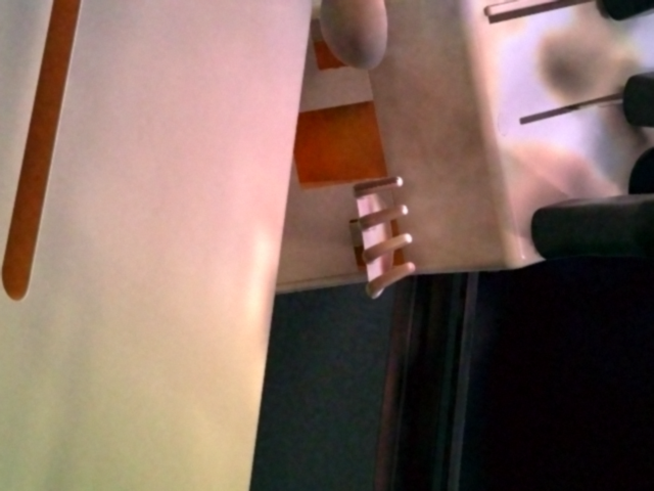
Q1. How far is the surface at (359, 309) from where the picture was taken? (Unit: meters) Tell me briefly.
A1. Around 0.675 meters.

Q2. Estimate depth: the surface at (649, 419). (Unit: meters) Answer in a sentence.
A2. Its depth is about 0.664 meters.

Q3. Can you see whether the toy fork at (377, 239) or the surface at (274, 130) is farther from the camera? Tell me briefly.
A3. Probably the toy fork at (377, 239).

